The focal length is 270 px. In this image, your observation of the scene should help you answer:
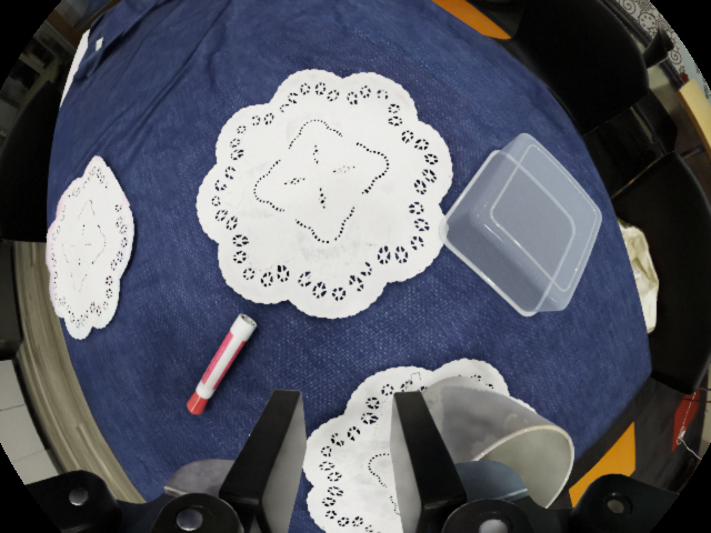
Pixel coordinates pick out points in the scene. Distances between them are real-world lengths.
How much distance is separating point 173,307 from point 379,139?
26.6cm

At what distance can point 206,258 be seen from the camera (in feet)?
0.786

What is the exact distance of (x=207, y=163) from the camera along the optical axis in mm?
250

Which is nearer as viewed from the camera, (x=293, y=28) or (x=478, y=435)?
(x=478, y=435)

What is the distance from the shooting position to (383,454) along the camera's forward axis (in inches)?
8.54

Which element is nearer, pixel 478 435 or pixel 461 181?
pixel 478 435

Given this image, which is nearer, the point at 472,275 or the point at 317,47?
the point at 472,275

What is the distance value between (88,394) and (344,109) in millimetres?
499

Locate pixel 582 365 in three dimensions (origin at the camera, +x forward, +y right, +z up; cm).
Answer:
(22.4, 26.3, -11.5)

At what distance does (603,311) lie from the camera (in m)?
0.230

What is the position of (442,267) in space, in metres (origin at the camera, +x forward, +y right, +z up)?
(0.238, 0.078, -0.001)

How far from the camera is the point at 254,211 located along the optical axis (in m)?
0.238

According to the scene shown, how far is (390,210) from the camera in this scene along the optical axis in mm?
239

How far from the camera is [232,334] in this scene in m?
0.212

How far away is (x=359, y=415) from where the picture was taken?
218 millimetres

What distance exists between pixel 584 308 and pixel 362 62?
38.6 centimetres

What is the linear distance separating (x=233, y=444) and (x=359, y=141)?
330 mm
